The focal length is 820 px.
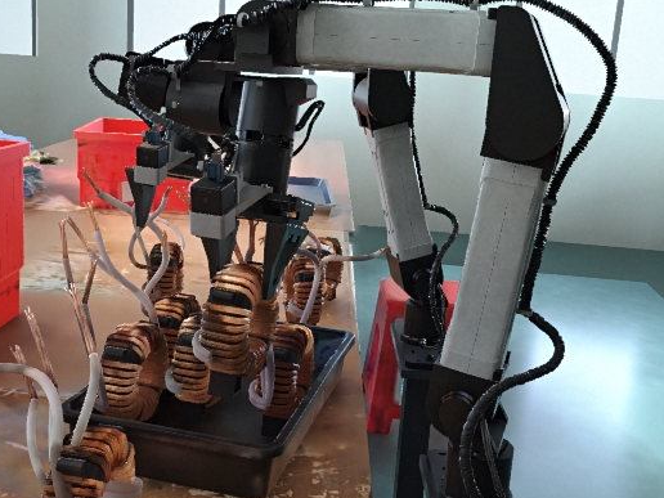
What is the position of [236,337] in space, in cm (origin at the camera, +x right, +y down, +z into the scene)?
(-8.7, 8.1, 74.1)

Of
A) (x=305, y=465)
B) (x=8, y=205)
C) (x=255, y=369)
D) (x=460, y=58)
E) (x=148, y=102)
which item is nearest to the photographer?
(x=460, y=58)

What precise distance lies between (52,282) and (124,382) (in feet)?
2.196

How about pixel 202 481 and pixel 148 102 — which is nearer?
pixel 202 481

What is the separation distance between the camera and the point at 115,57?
1.015 meters

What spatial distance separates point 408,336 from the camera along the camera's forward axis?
1.219m

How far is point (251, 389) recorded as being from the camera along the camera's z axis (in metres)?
0.912

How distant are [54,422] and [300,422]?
26.6cm

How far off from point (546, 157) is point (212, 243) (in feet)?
1.022

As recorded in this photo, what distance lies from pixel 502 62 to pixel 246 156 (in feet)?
0.811

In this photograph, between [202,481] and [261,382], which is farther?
[261,382]

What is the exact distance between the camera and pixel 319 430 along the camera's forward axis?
961 millimetres

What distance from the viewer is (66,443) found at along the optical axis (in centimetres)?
64.8

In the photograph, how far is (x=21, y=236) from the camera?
49.20 inches

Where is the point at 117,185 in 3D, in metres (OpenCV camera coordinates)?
(-0.563, -0.166, 2.134)

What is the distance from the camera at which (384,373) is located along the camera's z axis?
2.632 meters

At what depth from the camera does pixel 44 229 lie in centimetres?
185.8

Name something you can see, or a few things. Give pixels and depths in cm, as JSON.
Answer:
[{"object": "toroid", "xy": [97, 479], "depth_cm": 62.7}]
